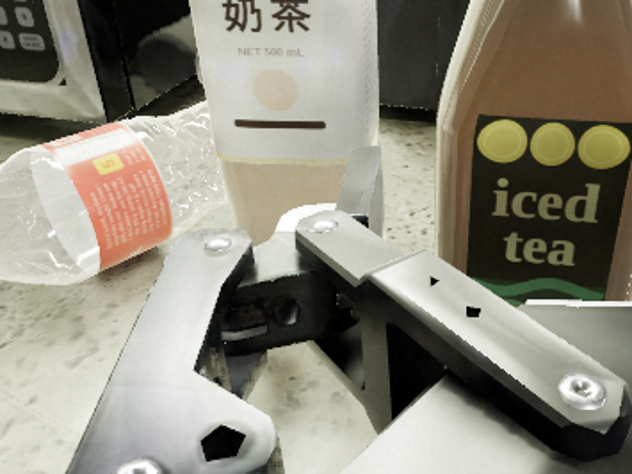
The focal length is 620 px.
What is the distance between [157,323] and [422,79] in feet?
1.173

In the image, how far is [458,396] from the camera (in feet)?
0.272

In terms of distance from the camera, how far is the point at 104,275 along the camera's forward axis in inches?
12.67

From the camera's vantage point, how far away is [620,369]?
8.2 cm

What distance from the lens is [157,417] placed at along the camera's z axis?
81mm

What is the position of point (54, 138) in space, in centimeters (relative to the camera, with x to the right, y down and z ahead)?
(-18.0, -7.2, 46.6)

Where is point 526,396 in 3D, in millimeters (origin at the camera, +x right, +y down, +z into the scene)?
(24, 18, 71)

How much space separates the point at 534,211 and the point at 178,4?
36.9 cm

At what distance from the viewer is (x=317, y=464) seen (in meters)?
0.220

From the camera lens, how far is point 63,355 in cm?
27.8

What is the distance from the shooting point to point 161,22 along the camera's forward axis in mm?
444

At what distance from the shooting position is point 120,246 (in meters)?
0.300
